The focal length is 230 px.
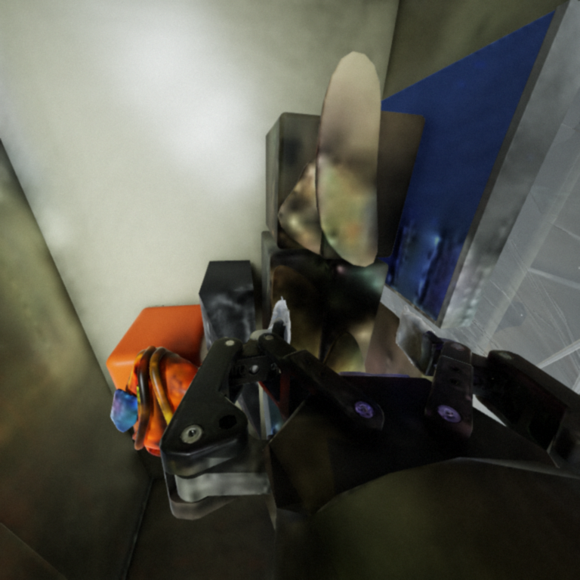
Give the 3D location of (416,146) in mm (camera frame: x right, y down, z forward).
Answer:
(73, -83, 133)

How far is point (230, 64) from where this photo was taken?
185 mm

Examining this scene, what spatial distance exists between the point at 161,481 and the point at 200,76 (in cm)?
57.5

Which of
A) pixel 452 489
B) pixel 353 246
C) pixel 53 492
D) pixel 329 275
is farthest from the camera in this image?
pixel 53 492

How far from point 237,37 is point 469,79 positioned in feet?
0.57

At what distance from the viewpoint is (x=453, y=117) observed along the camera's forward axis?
117 millimetres

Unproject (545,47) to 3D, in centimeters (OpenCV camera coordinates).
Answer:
(9.1, -8.6, 8.2)

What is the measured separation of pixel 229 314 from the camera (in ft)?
0.60

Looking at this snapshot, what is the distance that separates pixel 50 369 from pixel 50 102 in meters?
0.22

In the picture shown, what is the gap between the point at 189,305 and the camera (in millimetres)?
264

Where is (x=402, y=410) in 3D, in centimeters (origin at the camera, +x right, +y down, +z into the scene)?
(3.8, 4.1, 7.7)

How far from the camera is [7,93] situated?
0.17m

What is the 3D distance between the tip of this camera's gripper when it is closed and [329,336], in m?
0.02

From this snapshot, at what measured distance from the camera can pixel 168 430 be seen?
6.4cm

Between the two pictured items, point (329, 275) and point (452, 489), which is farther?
point (329, 275)

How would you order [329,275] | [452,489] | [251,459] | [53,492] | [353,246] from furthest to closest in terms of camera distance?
[53,492]
[329,275]
[353,246]
[251,459]
[452,489]

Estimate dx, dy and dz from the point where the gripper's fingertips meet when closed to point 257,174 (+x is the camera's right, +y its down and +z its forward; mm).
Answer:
(-69, -130, 49)

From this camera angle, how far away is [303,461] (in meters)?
0.06

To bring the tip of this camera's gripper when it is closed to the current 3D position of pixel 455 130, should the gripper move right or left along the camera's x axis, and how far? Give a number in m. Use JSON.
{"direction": "right", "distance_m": 0.047}

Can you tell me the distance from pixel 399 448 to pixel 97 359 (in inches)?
13.56

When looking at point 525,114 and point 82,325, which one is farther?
point 82,325

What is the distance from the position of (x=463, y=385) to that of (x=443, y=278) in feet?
0.22

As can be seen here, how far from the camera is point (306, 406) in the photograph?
0.256ft

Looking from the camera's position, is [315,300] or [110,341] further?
[110,341]

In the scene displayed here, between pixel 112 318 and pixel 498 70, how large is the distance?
1.167 feet

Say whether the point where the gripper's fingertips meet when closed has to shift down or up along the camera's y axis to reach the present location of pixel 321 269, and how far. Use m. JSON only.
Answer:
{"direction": "up", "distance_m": 0.034}

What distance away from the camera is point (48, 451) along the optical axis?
208 millimetres
